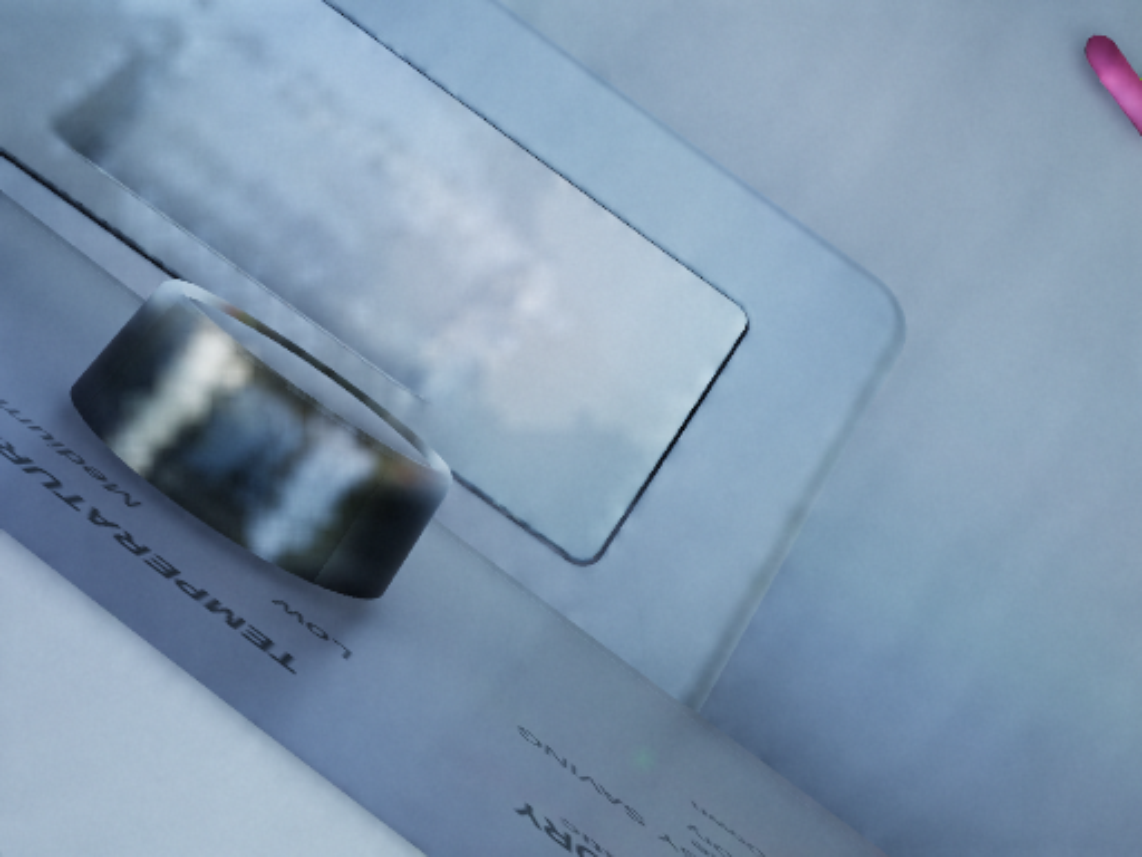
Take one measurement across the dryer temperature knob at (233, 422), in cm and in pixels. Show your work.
Physical size ≈ 4.7 cm
Opposite edges: (111, 341), (414, 543)
Apparent size = √((414 - 111)² + (543 - 341)²) = 364 px
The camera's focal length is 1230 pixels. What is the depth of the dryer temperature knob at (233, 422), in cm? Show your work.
Distance from the camera = focal length · physical size / apparent size = 1230 · 4.7 / 364 = 15.9 cm
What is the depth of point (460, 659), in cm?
17.9
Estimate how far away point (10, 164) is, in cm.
29.4
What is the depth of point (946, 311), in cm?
36.6
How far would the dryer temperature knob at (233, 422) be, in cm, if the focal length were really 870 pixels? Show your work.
Distance from the camera = focal length · physical size / apparent size = 870 · 4.7 / 364 = 11.2 cm
